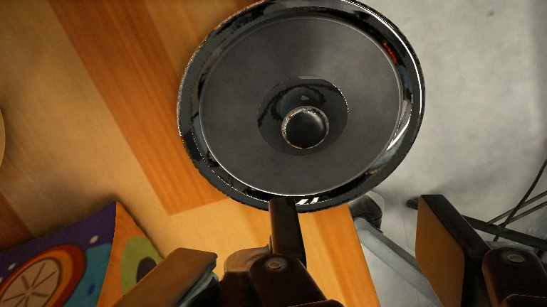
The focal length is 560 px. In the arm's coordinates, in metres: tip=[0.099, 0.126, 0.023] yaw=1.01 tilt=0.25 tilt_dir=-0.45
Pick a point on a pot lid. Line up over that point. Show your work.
Pot lid: at (243, 92)
Spot straight below the gripper: (327, 127)
Offset right in the image ≈ -0.032 m
Offset up in the image ≈ 0.011 m
Image right, in the arm's axes = (cos(yaw), sin(yaw)) = (cos(1.01), sin(1.01)) = (0.532, 0.847)
Image up, in the arm's axes = (-sin(yaw), cos(yaw)) = (-0.847, 0.532)
Move = offset right × image right + offset up × image up = -0.032 × (0.532, 0.847) + 0.011 × (-0.847, 0.532) = (-0.026, -0.021) m
Goal = tip + move = (0.099, 0.126) + (-0.026, -0.021) = (0.073, 0.105) m
Length of the move = √((-0.026)² + (-0.021)²) = 0.033 m
Already lined up (within 0.02 m)? 0.033 ≥ 0.02, so no
